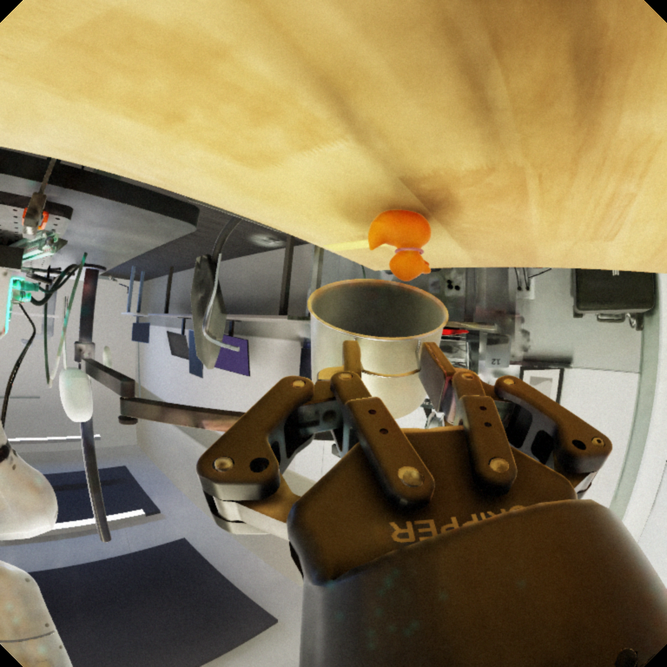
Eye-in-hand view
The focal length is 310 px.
the spot at pixel (86, 228) vs the orange toy at (416, 234), which is further away the spot at pixel (86, 228)
Estimate the real-world distance between the spot at pixel (2, 274) and the orange toy at (416, 234). Answer in m. A rough figure will do. 0.47 metres
How far back from the lens is the spot at pixel (386, 421) in m? A rough figure will do. 0.09 metres
Okay, the spot at pixel (531, 301) versus the spot at pixel (374, 46): which one's closer to the camera? the spot at pixel (374, 46)
